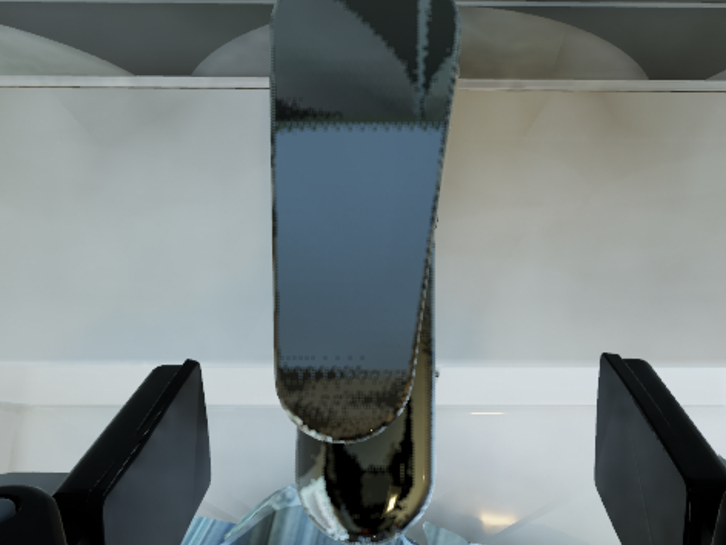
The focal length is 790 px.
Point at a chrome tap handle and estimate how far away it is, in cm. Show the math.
Location: (342, 125)
Endpoints: (270, 196), (439, 196)
Apparent span = 439 − 270 = 169 px
Real span ≈ 3.7 cm
Depth = focal length × real span / apparent span = 790 × 3.7 / 169 = 17.3 cm
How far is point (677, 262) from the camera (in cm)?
32.7
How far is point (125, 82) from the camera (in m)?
0.344
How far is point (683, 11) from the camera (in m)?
0.293
